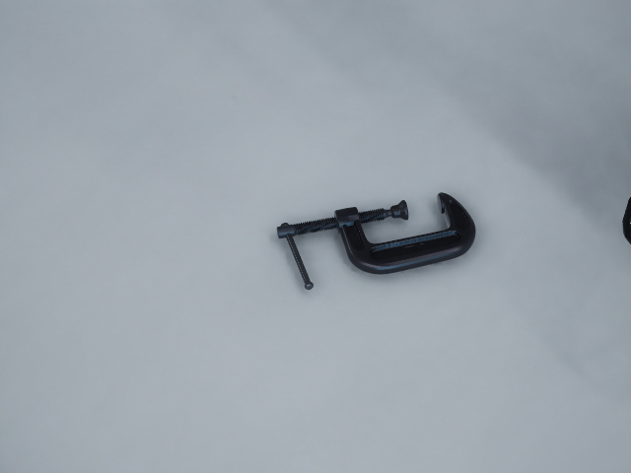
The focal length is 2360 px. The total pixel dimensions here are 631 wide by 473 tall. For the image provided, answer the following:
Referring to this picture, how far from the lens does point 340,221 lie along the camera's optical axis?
163.9 cm

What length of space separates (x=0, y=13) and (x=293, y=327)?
39.7 cm

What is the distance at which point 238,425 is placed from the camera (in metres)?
1.54

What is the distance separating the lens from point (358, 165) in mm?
1698

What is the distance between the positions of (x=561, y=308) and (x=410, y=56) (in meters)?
0.27

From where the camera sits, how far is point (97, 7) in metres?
1.82

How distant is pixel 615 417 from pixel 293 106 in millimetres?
364

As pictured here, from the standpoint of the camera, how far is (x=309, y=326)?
1.60 m

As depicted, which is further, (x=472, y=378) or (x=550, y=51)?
(x=550, y=51)

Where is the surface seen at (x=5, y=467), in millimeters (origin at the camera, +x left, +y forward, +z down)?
(201, 1525, 150)

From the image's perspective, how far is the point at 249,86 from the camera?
5.764 ft

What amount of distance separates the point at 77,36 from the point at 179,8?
0.272ft

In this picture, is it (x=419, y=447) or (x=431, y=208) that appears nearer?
(x=419, y=447)

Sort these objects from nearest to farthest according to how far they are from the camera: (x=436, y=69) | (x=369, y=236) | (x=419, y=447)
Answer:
(x=419, y=447) → (x=369, y=236) → (x=436, y=69)

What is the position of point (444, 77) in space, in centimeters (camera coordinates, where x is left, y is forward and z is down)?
(-9.6, 175.7, -11.9)

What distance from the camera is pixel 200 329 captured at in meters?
1.60

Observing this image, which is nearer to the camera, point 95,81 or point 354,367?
point 354,367

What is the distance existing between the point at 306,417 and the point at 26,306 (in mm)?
217

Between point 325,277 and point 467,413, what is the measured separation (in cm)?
15.3

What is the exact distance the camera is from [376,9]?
5.938 ft

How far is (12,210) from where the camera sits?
1.68 meters

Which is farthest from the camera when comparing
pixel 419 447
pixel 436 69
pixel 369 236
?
pixel 436 69

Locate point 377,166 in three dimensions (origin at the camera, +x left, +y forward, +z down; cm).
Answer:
(-4.4, 169.7, -5.1)
